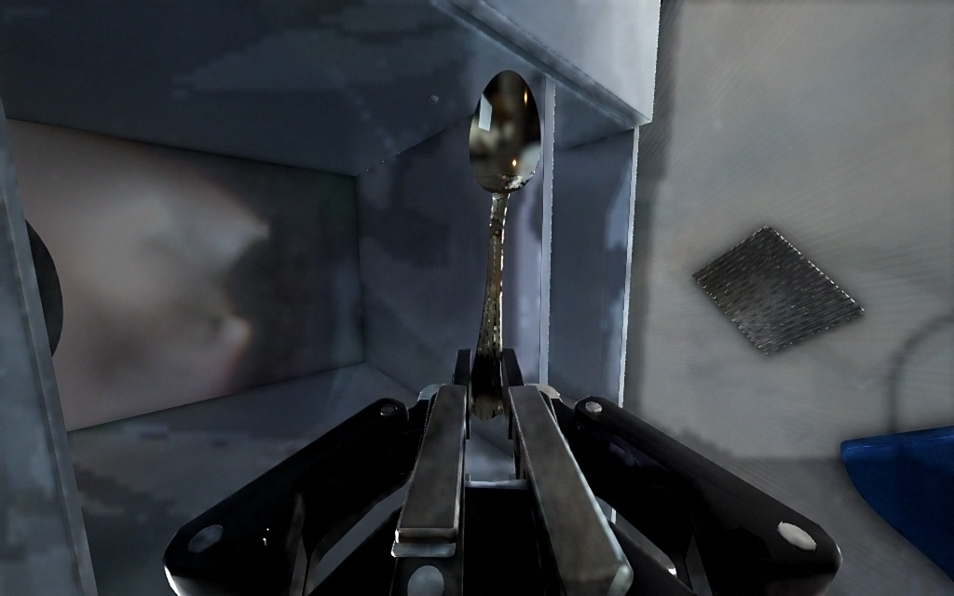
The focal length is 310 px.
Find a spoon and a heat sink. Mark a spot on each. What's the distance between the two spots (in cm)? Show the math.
Spoon: pixel (515, 149), depth ≈ 14.1 cm
Heat sink: pixel (781, 317), depth ≈ 23.8 cm
Gap in the image plane ≈ 23.1 cm
Depth gap = 23.8 - 14.1 = 9.7 cm
Total distance = sqrt(gap in the image plane^2 + depth gap^2) = sqrt(23.1^2 + 9.7^2) = 25.1 cm
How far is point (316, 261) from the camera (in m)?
0.36
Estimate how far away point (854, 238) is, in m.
0.21
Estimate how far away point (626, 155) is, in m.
0.24
